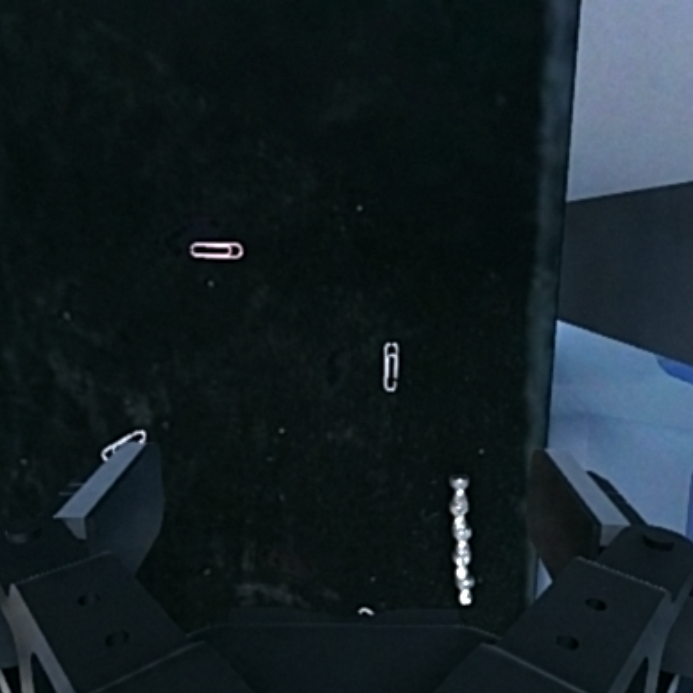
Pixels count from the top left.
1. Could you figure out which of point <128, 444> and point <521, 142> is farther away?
Point <521, 142>, I'd say.
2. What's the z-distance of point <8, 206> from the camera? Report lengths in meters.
The camera is 0.339 meters from point <8, 206>.
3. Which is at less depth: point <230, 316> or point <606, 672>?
The nearer one is point <606, 672>.
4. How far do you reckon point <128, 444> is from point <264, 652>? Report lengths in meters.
Estimated: 0.074 meters.
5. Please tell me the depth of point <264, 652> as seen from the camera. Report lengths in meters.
I'd say 0.076 meters.
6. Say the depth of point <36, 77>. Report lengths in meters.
Its depth is about 0.329 meters.
